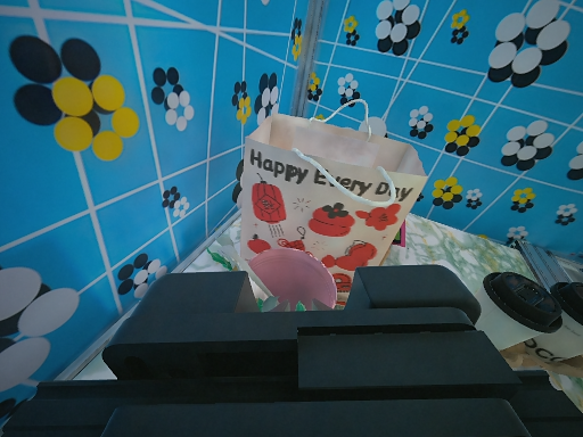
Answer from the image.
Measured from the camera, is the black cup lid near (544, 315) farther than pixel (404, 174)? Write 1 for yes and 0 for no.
1

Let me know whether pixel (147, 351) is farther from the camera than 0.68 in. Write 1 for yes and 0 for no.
1

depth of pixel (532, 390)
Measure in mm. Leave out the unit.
35

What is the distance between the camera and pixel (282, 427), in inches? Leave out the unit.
1.1

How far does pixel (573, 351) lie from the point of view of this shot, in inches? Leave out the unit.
13.5

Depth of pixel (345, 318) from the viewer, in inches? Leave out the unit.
1.5

